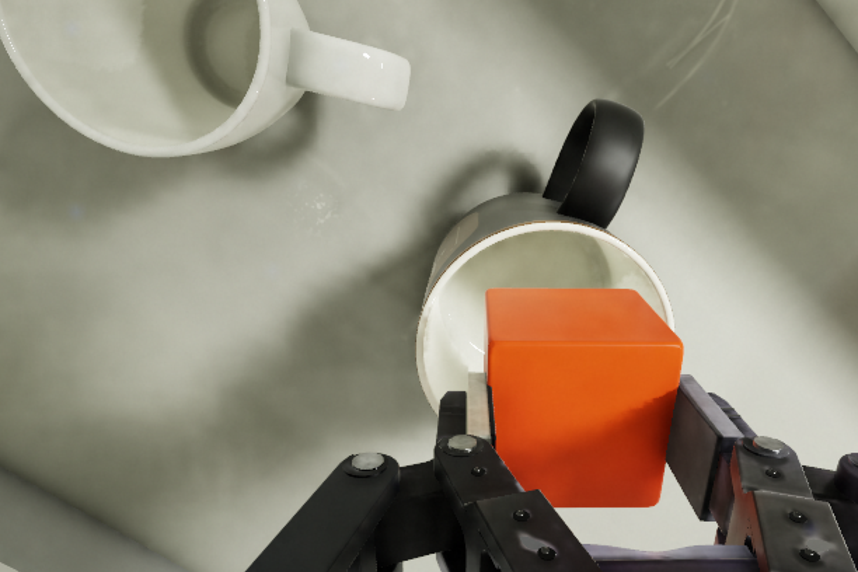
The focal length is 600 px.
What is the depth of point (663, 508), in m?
0.346
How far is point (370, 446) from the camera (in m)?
0.324
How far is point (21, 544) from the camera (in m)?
0.300
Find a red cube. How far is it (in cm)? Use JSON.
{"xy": [593, 407], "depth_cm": 15.3}
